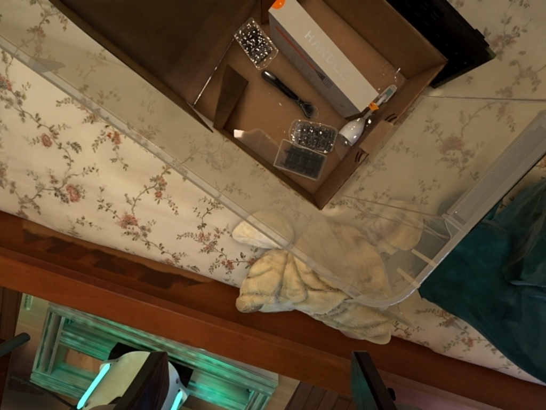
(1) Am I to the right of the razor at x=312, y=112, meaning I should slide left?
(a) Yes
(b) No
Solution: b
(2) Am I to the right of the surface at x=211, y=258, meaning I should slide left?
(a) Yes
(b) No
Solution: a
(3) Am I to the right of the long box near x=316, y=45, meaning I should slide left?
(a) No
(b) Yes
Solution: a
(4) Am I to the right of the surface at x=537, y=347, meaning I should slide left?
(a) Yes
(b) No
Solution: b
(5) Am I to the right of the surface at x=244, y=262, meaning I should slide left?
(a) Yes
(b) No
Solution: a
(6) From the gripper's perspective, how far above or below its aim is the long box near x=316, y=45?
(a) down 25.7 centimeters
(b) up 25.7 centimeters
Solution: b
(7) To get the razor straight ahead of the gripper, up or down in its camera view?
(a) down
(b) up
Solution: b
